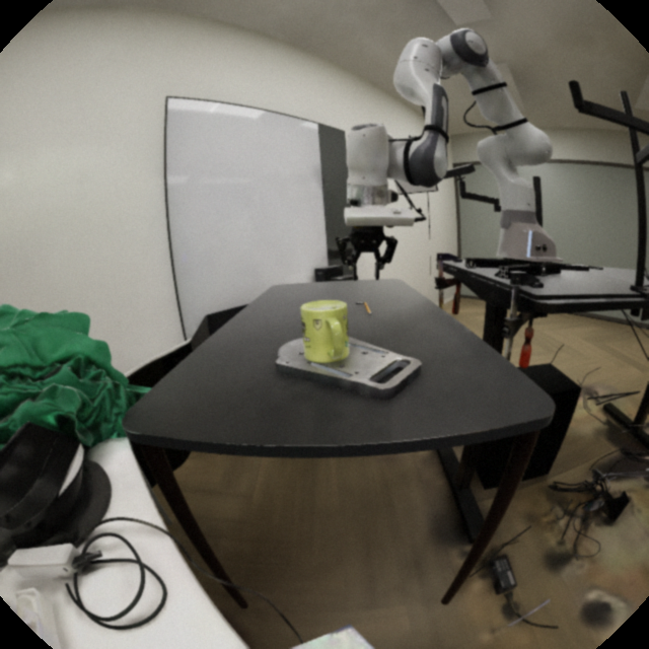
the silver metal plate at column 361, row 356 to the yellow green cup at column 318, row 341 dist ... 9 cm
the charger at column 96, row 555 z-depth ... 15 cm
camera distance the spot at column 467, row 343 minus the yellow green cup at column 318, row 341 ... 10 cm
the spot at column 363, row 445 depth estimate ... 33 cm
the spot at column 300, row 129 rearward offset from the silver metal plate at column 361, row 356 ... 126 cm
nearer to lens (the spot at column 220, row 536 / the spot at column 170, row 547) ... the spot at column 170, row 547
distance between the charger at column 96, row 555 and the spot at column 170, row 547 ... 8 cm
the spot at column 101, row 104 depth from viewpoint ... 87 cm
